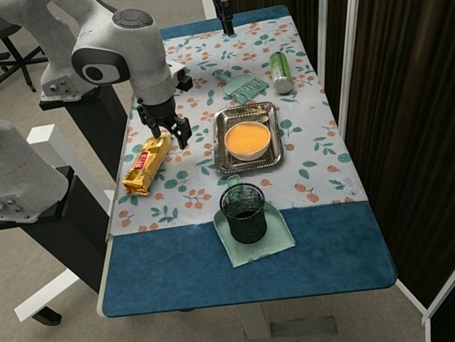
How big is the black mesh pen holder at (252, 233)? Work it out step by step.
Actual span: about 13.2 cm
Edge pixels: (240, 183), (245, 243)
Span in pixels = sqrt((245 - 240)^2 + (243 - 183)^2) = 60 px
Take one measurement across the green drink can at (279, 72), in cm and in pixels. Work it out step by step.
Actual span: about 5.6 cm
Edge pixels: (271, 74), (289, 70)
Span in pixels = sqrt((289 - 271)^2 + (74 - 70)^2) = 18 px
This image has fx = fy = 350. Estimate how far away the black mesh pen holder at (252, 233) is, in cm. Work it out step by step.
Distance from the camera = focal length * actual span / span in pixels = 350 * 13.2 / 60 = 77.0 cm
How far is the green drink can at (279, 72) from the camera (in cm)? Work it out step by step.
Distance from the camera = focal length * actual span / span in pixels = 350 * 5.6 / 18 = 108.9 cm
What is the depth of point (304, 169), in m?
0.872
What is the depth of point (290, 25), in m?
1.329
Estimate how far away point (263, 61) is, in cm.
120.7
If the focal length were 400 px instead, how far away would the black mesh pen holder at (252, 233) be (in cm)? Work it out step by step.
Distance from the camera = focal length * actual span / span in pixels = 400 * 13.2 / 60 = 88.0 cm
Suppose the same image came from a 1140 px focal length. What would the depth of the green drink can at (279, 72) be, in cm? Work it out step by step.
Distance from the camera = focal length * actual span / span in pixels = 1140 * 5.6 / 18 = 354.7 cm
